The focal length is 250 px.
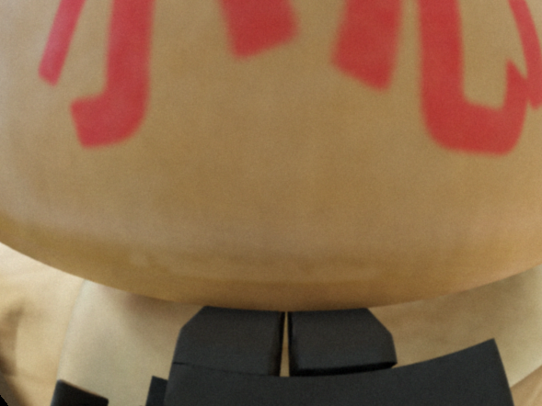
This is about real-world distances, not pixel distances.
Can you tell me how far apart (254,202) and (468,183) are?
0.04 meters

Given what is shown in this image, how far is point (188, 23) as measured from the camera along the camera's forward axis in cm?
3.0

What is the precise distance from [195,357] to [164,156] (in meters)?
0.04

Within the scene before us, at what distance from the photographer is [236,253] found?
0.04 m

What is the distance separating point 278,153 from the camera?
0.123 feet

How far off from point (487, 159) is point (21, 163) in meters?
0.11

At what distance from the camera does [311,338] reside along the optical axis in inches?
1.65

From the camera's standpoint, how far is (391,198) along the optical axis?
0.04m

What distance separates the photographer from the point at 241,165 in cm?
3.9

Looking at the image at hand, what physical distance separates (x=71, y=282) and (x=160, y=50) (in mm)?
327

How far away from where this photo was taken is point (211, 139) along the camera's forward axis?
0.04 meters

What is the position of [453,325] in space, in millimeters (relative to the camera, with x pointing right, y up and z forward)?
(177, -128, 177)

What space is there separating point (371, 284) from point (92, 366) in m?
0.27

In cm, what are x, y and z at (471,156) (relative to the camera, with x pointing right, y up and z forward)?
(3.8, 0.8, 3.5)

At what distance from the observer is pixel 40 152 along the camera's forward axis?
0.132 ft

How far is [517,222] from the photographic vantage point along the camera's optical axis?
0.132 feet

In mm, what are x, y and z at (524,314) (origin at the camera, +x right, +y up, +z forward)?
(293, -145, 158)

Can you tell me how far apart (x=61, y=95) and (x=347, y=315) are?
0.251 ft
